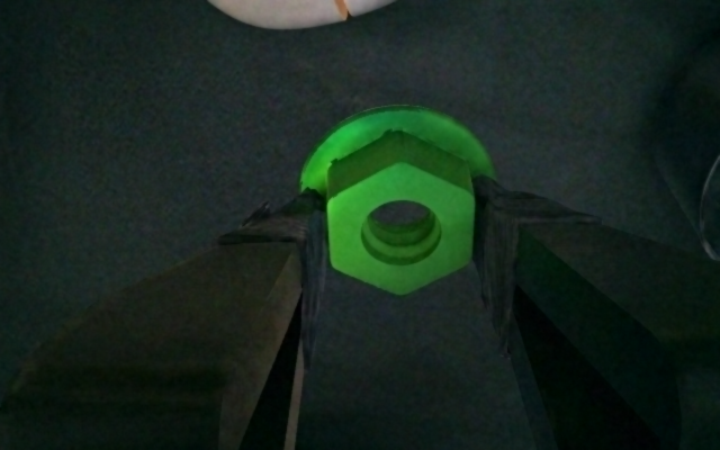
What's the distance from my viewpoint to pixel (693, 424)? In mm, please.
Roughly 74 mm
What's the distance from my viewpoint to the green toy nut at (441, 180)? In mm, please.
Roughly 135 mm
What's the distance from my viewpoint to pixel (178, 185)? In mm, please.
Roughly 212 mm
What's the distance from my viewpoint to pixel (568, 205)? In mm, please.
Roughly 219 mm
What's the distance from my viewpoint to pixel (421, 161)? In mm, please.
Roughly 136 mm
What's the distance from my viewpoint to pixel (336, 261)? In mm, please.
Roughly 144 mm
